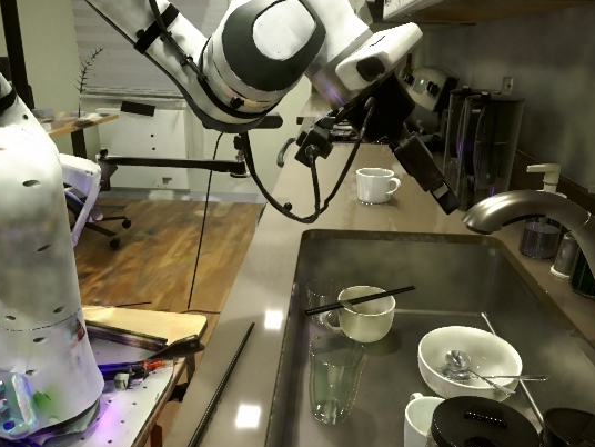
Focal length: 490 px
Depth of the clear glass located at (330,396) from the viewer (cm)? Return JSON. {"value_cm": 71.0}
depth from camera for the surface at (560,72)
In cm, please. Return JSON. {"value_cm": 108.6}
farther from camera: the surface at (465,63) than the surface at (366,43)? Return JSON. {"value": true}
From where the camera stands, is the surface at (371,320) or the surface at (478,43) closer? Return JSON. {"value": "surface at (371,320)"}
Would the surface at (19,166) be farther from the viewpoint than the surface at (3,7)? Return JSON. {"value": false}
